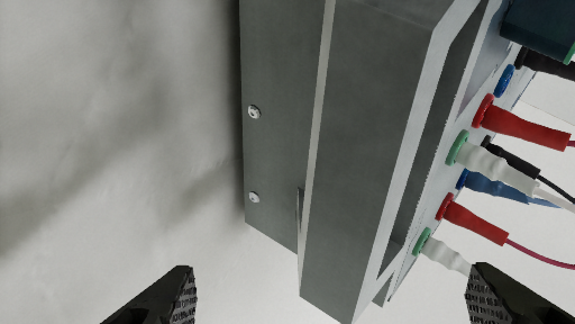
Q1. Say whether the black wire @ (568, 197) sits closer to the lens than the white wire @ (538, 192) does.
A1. Nope.

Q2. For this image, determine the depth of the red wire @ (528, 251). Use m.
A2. Around 0.230 meters.

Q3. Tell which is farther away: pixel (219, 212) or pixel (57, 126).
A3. Pixel (219, 212).

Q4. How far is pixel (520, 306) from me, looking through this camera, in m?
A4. Around 0.108 meters.

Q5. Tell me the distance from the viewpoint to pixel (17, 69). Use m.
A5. Around 0.125 meters.

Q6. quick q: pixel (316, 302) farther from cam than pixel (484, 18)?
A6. Yep.

